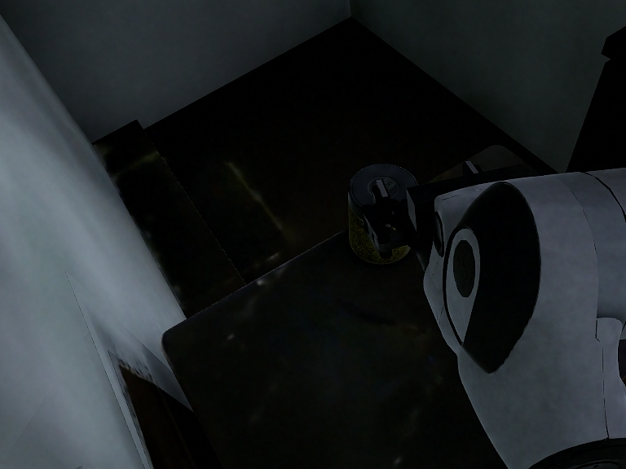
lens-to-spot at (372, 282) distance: 73 centimetres.
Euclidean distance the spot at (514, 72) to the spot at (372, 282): 122 centimetres.
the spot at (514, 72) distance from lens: 167 centimetres.
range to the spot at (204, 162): 203 centimetres.
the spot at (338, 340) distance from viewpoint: 68 centimetres.
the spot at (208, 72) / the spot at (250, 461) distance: 185 centimetres.
